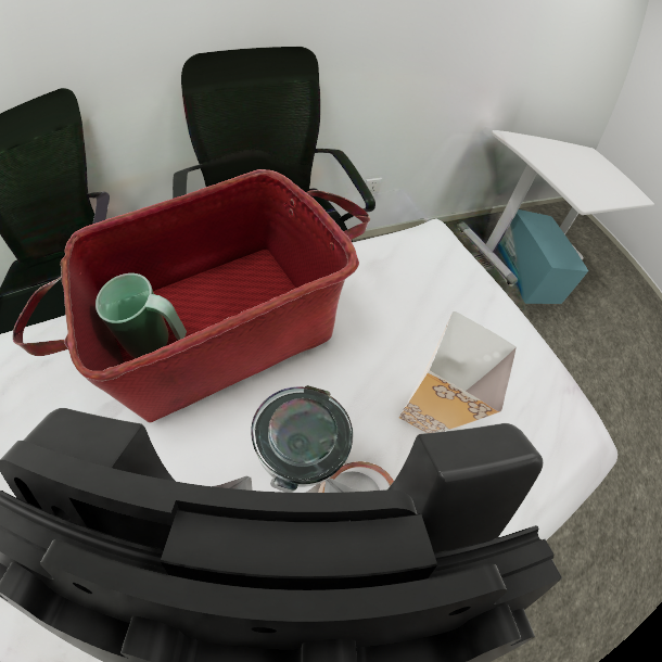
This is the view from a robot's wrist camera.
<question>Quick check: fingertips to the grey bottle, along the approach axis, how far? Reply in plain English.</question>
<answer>Around 7.6 centimeters forward.</answer>
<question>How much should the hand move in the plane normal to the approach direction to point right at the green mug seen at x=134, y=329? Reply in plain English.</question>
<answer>Move the gripper 21.7 centimeters left and 4.0 centimeters down.</answer>
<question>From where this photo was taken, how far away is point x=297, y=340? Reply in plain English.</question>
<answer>I'd say 46.4 centimeters.</answer>
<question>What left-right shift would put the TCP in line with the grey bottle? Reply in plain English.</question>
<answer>Estimate: 0.9 centimeters right.</answer>
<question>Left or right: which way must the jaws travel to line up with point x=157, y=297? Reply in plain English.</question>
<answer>My answer: left.</answer>
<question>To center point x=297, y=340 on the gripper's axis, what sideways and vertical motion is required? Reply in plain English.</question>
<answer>The in-plane displacement from the gripper axis to point x=297, y=340 amounts to 0.1 centimeters right and 7.4 centimeters down.</answer>
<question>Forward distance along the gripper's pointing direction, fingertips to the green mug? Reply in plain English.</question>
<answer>About 26.6 centimeters along the axis.</answer>
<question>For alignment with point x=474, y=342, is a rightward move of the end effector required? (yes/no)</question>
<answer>Yes</answer>
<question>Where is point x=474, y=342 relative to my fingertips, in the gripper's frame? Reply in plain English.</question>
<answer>The TCP reaches point x=474, y=342 after a tool-frame translation of 21.7 centimeters right, 3.9 centimeters down and 22.4 centimeters forward.</answer>
